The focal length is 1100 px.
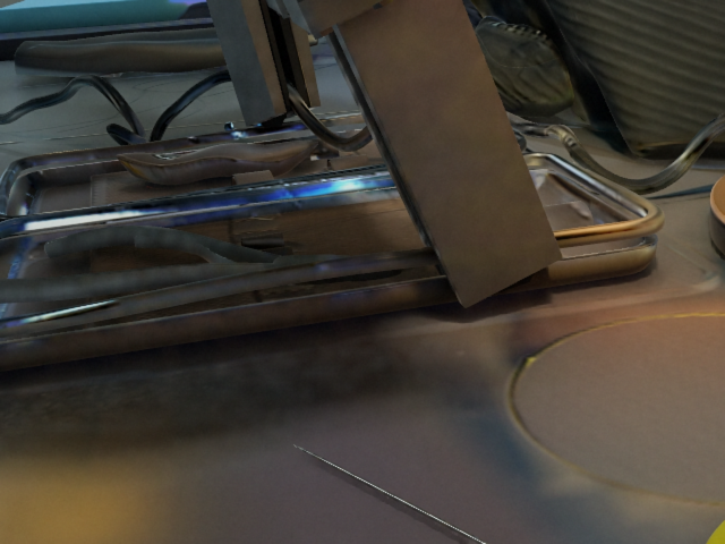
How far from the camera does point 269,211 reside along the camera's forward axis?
0.314 metres

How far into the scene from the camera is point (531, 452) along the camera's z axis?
0.607 feet

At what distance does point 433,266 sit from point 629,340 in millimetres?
53

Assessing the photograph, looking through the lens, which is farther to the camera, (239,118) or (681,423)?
(239,118)

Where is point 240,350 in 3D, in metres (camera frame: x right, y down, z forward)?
(-0.026, 0.017, 0.236)

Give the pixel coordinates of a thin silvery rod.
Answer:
(390,495)

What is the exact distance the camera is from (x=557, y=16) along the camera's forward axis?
0.380 metres

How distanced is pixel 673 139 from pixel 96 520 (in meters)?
0.230

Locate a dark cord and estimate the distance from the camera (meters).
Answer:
(137, 138), 0.396 meters

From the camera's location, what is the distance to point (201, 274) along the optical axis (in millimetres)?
249

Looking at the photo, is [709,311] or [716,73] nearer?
[709,311]

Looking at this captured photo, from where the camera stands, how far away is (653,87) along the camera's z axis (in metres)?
0.351

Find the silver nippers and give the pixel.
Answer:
(24,291)

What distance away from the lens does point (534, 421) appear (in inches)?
7.70

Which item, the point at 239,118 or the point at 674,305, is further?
the point at 239,118

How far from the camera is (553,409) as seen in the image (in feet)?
0.653

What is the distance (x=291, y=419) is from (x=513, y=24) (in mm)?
257

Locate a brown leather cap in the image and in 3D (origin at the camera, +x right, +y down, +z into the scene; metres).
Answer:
[278,166], at (-0.027, -0.034, 0.355)

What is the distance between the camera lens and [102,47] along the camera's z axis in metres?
0.615

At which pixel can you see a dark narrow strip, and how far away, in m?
[165, 52], 0.609 m

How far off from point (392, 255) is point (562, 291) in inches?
1.68

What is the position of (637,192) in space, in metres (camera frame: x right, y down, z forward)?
(0.077, -0.022, 0.309)
